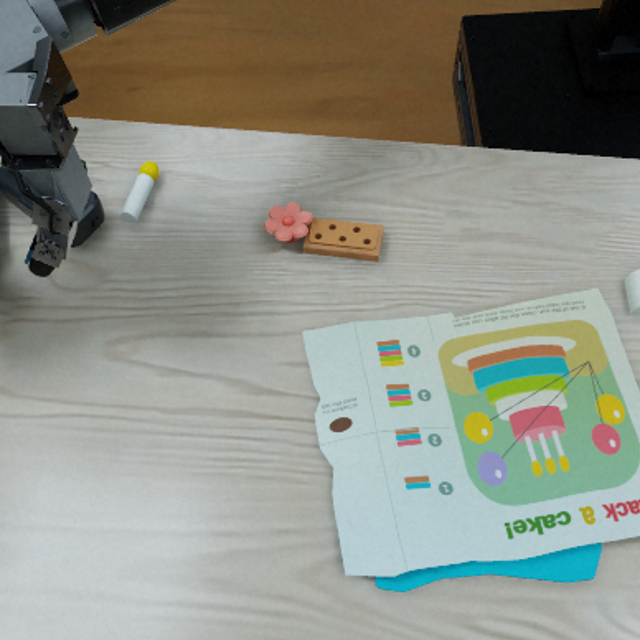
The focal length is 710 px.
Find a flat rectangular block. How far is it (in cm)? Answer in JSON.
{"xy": [347, 235], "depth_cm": 59.3}
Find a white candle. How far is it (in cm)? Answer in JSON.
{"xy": [141, 187], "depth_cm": 62.6}
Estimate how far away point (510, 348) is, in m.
0.55
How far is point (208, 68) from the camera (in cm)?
179.8
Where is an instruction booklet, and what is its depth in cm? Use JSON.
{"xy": [563, 411], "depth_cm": 51.8}
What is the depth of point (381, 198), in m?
0.62
